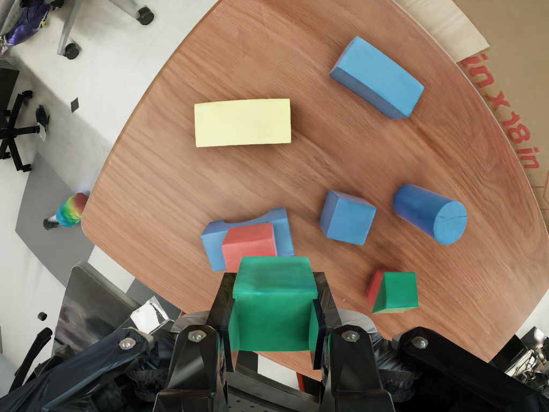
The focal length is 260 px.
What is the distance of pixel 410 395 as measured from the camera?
5.3cm

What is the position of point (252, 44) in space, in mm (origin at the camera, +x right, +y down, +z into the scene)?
(-16, -119, 165)

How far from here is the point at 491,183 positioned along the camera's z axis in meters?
0.195

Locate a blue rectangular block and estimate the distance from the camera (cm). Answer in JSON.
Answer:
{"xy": [365, 64], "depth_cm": 14.4}

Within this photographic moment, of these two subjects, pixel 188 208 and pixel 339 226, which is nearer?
pixel 339 226

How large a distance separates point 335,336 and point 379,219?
15.9cm

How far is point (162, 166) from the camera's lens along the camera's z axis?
18.7 cm

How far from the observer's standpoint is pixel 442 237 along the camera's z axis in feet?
0.459

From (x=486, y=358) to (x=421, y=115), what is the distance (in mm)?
402

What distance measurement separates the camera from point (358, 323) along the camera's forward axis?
0.242ft

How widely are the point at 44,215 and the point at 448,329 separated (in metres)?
1.569

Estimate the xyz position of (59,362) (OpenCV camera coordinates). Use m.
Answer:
(-0.257, 0.187, 0.191)

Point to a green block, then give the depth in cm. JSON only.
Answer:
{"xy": [390, 296], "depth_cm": 17.0}

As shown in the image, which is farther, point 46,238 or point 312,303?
point 46,238

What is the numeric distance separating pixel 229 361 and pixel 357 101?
0.602 ft

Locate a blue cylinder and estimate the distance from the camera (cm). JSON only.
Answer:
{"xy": [407, 204], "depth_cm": 17.2}

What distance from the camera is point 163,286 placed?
0.214 m

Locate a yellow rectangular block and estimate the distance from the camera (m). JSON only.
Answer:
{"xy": [261, 122], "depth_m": 0.152}

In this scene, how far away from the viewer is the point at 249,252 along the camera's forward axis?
0.141 metres

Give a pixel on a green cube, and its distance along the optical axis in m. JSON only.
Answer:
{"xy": [282, 292], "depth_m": 0.084}

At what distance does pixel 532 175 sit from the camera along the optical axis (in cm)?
20.2

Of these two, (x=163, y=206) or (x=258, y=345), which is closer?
(x=258, y=345)
